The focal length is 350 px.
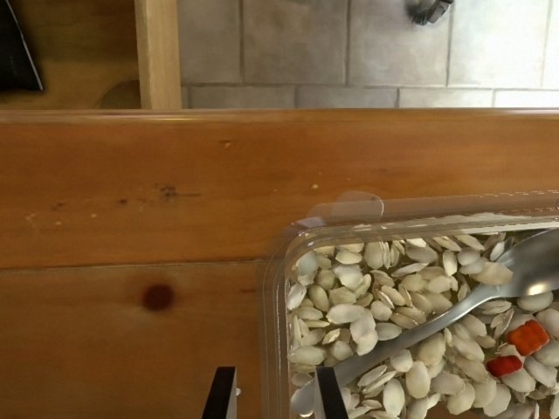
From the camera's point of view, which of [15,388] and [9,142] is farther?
[15,388]

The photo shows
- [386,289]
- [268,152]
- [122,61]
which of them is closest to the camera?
[386,289]

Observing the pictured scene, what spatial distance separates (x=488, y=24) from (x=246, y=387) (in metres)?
1.25

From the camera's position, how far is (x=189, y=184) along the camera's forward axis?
0.20 meters

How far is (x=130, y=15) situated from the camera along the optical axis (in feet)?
1.35

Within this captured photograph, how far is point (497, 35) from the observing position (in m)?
1.05

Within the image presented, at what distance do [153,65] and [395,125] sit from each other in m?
0.23

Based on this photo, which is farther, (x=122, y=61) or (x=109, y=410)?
(x=122, y=61)

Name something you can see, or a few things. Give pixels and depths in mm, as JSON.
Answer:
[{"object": "orange jelly sweet", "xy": [534, 333], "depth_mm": 175}, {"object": "pumpkin seed", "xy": [389, 328], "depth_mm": 181}, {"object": "metal spoon", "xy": [534, 260], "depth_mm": 177}, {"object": "red jelly sweet", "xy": [510, 366], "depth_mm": 175}]

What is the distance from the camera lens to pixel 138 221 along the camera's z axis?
0.646 ft

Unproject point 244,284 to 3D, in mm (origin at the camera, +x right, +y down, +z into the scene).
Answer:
(-21, 45, 208)

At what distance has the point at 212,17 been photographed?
0.98 metres

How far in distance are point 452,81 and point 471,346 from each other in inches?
42.91

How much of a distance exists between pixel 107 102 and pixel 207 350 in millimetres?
333

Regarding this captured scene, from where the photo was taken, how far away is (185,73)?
1.00 m

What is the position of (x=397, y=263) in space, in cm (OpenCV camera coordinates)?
(6.5, 2.9, 19.0)

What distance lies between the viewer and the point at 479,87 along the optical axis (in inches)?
42.33

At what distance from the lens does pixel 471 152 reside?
20.6 centimetres
